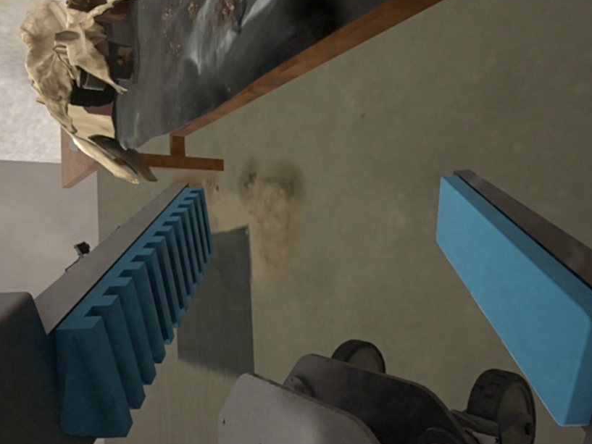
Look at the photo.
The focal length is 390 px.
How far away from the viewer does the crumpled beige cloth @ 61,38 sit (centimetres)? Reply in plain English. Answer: The crumpled beige cloth @ 61,38 has a depth from the camera of 68.9cm.
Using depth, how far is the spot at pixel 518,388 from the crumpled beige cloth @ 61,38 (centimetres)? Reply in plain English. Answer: The segment joining the spot at pixel 518,388 and the crumpled beige cloth @ 61,38 has a length of 99.2cm.
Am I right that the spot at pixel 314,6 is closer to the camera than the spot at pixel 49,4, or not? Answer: yep
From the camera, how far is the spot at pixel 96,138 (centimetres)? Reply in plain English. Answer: The distance from the camera to the spot at pixel 96,138 is 82.6cm.
